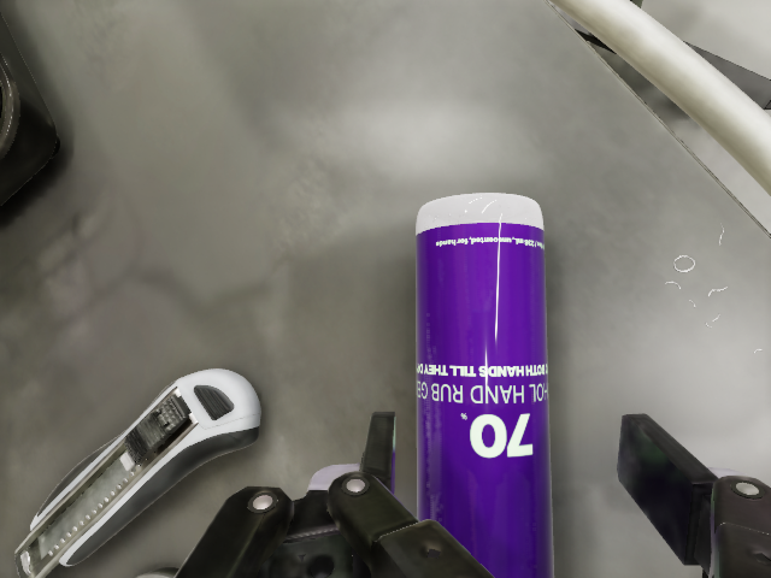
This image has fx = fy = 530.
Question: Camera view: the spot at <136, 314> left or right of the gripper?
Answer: Left.

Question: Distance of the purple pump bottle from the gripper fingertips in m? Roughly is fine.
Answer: 0.03 meters.

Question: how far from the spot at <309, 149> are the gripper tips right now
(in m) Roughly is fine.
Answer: 0.16 meters.

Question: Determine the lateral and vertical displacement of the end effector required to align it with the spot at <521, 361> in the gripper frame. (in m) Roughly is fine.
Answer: 0.01 meters right, 0.02 meters up.

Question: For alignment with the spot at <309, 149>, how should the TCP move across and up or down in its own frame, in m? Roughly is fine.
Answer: 0.08 meters left, 0.09 meters up.

